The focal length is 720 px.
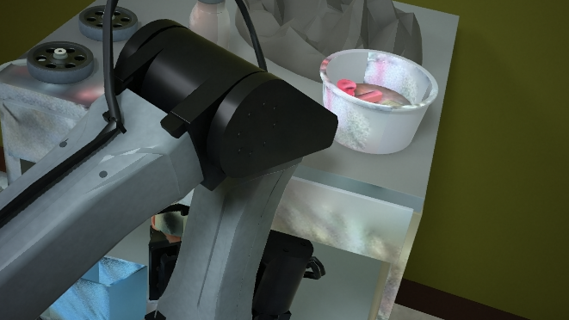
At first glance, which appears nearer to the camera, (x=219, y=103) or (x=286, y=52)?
(x=219, y=103)

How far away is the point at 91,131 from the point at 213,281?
0.170 metres

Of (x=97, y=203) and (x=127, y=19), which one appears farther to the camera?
(x=127, y=19)

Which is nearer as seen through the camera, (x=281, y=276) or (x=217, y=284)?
(x=217, y=284)

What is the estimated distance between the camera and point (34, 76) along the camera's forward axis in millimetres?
588

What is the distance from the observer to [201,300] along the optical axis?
519 mm

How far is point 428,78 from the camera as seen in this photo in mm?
581

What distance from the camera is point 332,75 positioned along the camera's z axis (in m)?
0.594

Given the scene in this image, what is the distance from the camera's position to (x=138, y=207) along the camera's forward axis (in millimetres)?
388

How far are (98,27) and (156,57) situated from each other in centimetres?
26.8

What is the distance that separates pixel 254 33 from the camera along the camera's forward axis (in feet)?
1.664

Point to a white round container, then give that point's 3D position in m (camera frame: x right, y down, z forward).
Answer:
(405, 73), at (0.101, -0.073, 0.603)

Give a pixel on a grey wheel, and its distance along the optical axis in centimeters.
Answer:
(66,59), 59.9 centimeters

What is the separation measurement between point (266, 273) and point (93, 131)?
23.6 centimetres

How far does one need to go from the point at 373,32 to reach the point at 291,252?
0.231 metres

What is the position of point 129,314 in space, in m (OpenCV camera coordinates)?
(-0.159, 0.159, 0.736)

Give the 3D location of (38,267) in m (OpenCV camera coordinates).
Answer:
(-0.121, 0.053, 0.352)

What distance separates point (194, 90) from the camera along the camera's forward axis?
38.8 centimetres

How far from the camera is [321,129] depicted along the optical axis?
46.7cm
